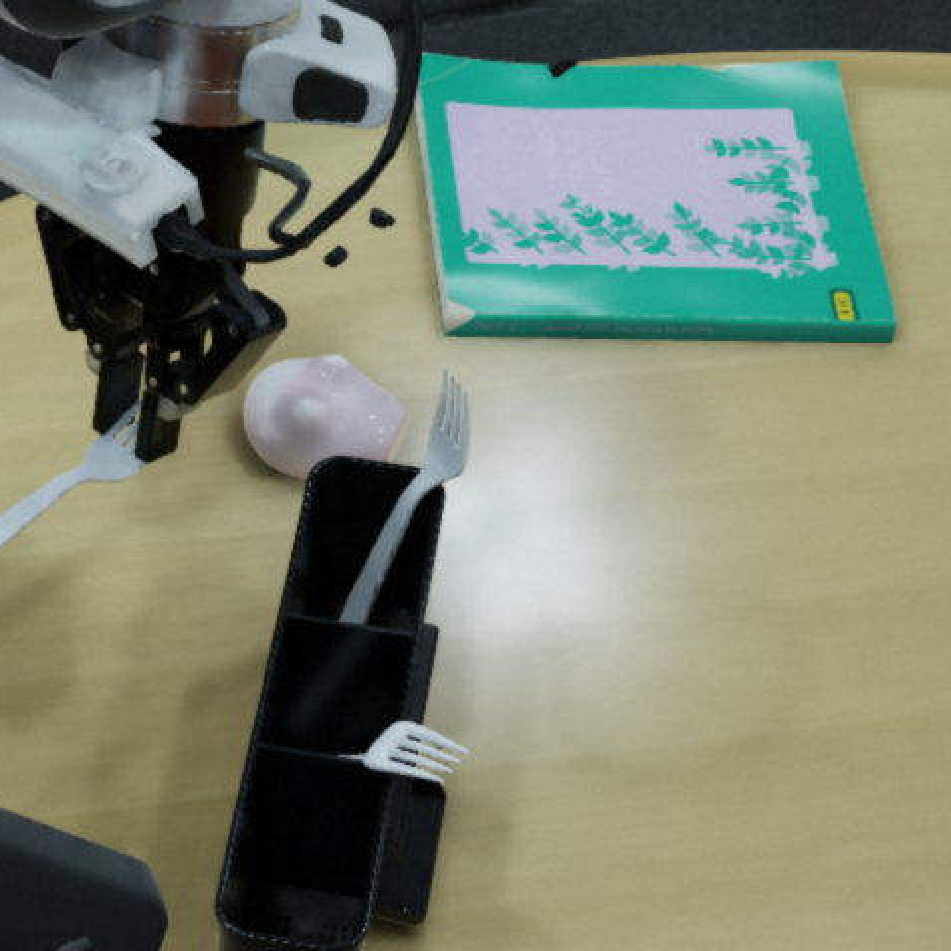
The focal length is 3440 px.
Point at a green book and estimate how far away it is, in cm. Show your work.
Position in the image: (565, 189)
Edges: (426, 194), (867, 201)
Size in the image = sqrt((867 - 426)**2 + (201 - 194)**2) = 441 px
True size ~ 23.3 cm
Distance from the camera = focal length * true size / size in the image = 3440 * 23.3 / 441 = 181.8 cm
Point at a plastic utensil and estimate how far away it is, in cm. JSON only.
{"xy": [438, 452], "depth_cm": 151.4}
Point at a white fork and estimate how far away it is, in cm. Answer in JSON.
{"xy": [107, 460], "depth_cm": 154.8}
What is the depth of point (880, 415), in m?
1.719
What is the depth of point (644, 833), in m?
1.540
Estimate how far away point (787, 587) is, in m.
1.640
